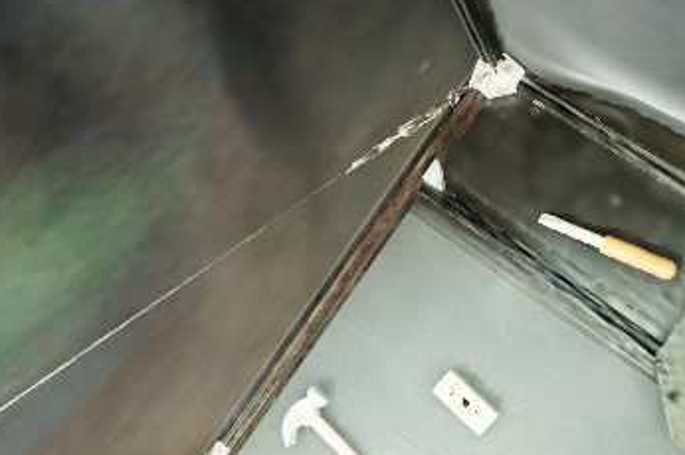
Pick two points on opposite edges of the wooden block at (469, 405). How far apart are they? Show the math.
Physical span ≈ 7.0 cm
Endpoints: (442, 379), (488, 424)
Span in pixels = √((488 - 442)² + (424 - 379)²) = 64 px
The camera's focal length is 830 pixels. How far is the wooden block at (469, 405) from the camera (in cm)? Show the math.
Distance = focal length × physical span / span in pixels = 830 × 7.0 / 64 = 90.8 cm
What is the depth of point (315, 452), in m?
0.999
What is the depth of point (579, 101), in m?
1.037
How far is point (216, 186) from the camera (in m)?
0.633
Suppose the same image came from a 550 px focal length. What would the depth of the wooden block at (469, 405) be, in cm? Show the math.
Distance = focal length × physical span / span in pixels = 550 × 7.0 / 64 = 60.2 cm
